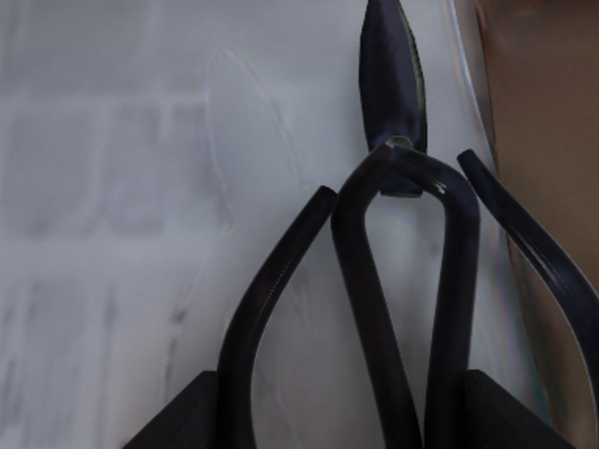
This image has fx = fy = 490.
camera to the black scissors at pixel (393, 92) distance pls 13.3 cm
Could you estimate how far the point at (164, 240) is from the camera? 16.7 cm
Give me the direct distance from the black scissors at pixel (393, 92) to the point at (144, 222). 9.4 cm
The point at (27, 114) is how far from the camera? 18.9 cm
